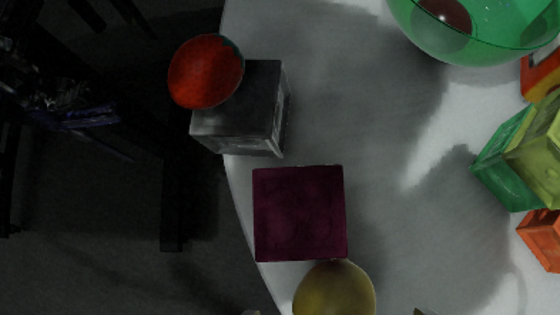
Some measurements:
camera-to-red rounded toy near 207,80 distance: 6 inches
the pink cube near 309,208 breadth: 2 inches
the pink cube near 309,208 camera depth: 7 inches
